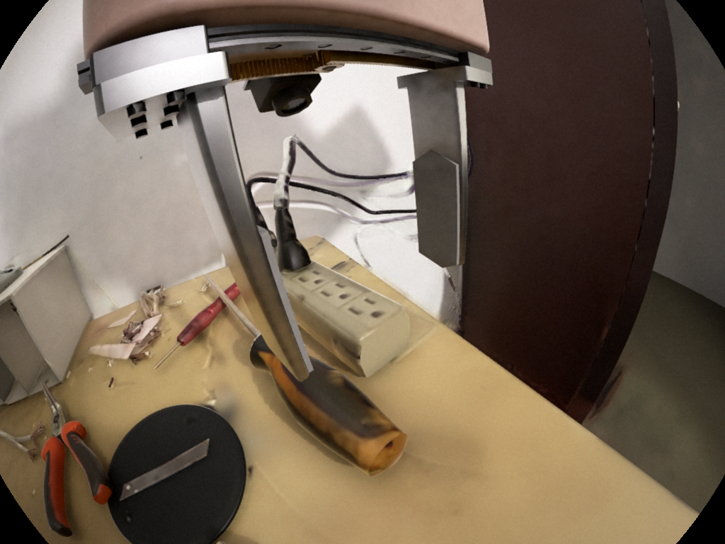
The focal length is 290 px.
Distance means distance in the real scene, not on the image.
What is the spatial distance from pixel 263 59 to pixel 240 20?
0.036 m

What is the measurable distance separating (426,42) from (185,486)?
0.756 feet

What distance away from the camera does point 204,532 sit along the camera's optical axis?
0.081 meters

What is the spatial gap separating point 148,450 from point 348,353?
0.149 meters

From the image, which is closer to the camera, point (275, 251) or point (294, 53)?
point (294, 53)

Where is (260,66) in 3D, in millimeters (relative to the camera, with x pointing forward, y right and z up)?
(71, -33, 65)

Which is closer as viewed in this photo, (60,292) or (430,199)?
(430,199)

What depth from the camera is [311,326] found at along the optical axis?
195 millimetres

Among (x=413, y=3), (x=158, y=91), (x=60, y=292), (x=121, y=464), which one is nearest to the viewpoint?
(x=158, y=91)

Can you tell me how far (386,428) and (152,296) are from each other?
0.329 meters

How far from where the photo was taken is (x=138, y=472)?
10.4cm

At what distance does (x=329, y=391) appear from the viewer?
0.407 feet

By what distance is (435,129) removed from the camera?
0.111 metres

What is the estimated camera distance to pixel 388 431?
107 mm

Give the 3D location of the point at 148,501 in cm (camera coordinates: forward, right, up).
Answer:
(8.9, -11.8, -12.7)

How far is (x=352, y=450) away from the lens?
10.4 cm

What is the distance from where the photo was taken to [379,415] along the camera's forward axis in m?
0.116
